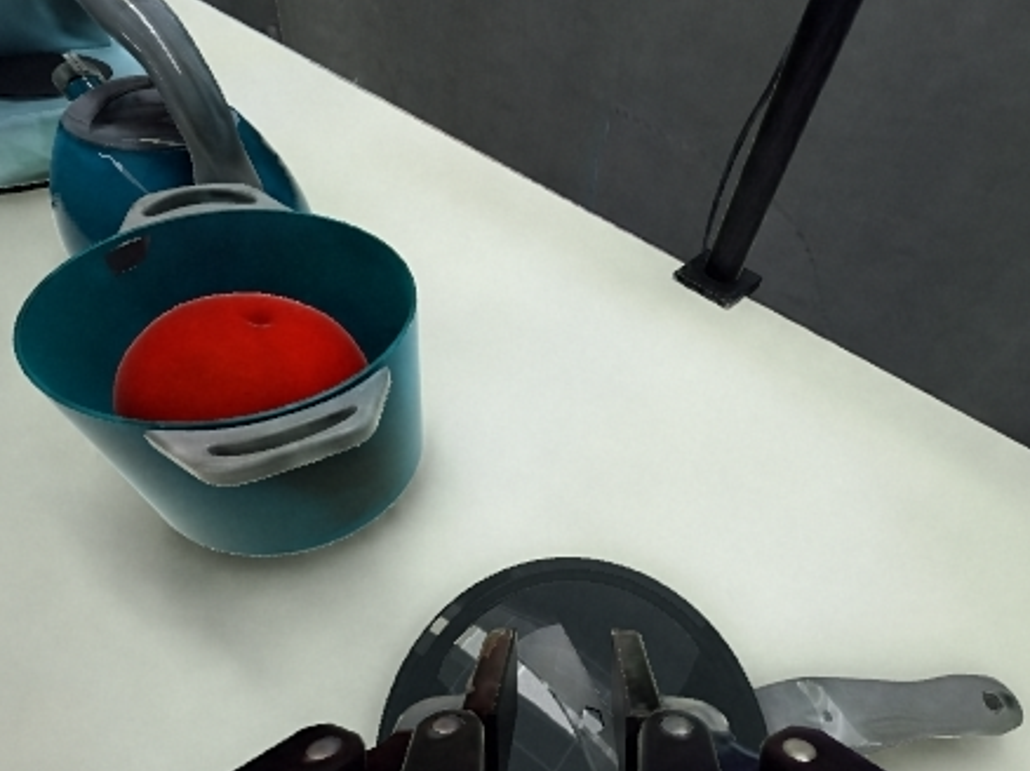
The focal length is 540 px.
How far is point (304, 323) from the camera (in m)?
0.18
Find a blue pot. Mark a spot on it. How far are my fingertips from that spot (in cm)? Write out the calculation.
Where the fingertips would meet: pixel (563, 670), depth ≈ 13.6 cm
Blue pot: pixel (302, 452), depth ≈ 13.9 cm
Forward = object depth − fingertip depth = 13.9 − 13.6 = 0.3 cm
Right of the fingertips ≈ -6.7 cm
Down from the fingertips ≈ -5.4 cm
Straight-line distance = √(forward² + right² + down²) = √(0.3² + (-6.7)² + (-5.4)²) = 8.6 cm
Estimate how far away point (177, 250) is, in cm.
20.4
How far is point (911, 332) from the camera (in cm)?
76.0
